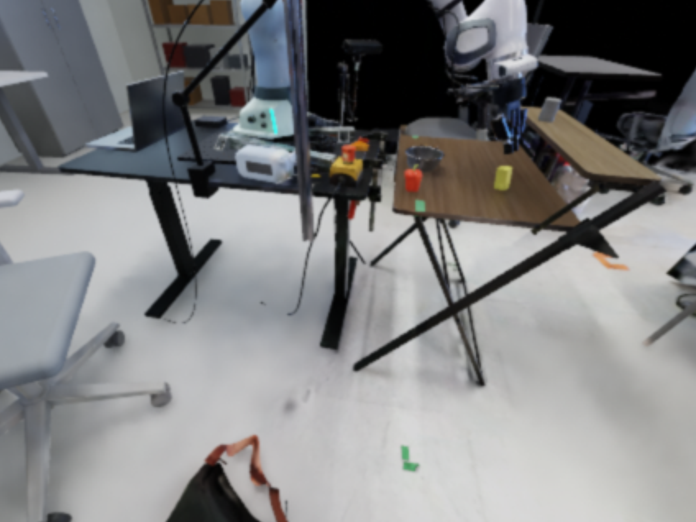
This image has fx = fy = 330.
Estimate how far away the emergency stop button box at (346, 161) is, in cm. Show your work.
Physical size ≈ 10.8 cm
Opposite edges: (346, 146), (346, 186)
Size in the image = 186 - 146 = 40 px
Depth = focal length × physical size / size in the image = 330 × 10.8 / 40 = 89.1 cm
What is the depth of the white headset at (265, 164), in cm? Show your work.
Physical size ≈ 16.7 cm
Opposite edges: (236, 160), (293, 168)
Size in the image = √((293 - 236)² + (168 - 160)²) = 58 px
Depth = focal length × physical size / size in the image = 330 × 16.7 / 58 = 95.0 cm
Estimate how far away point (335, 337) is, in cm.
132.6
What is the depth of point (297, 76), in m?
0.712
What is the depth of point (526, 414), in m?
1.130
